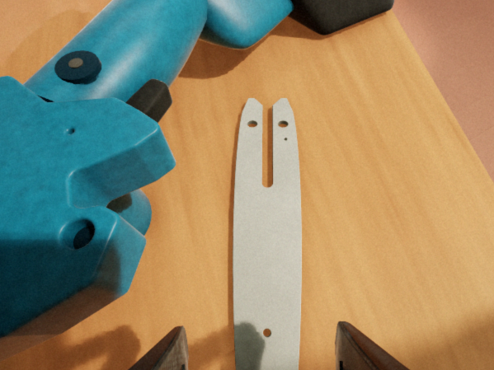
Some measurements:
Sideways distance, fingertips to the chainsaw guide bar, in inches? 0.4 in right
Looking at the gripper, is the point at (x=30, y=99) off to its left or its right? left
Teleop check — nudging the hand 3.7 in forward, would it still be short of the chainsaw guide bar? no
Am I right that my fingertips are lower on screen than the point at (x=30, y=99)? yes
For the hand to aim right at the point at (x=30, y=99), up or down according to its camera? up
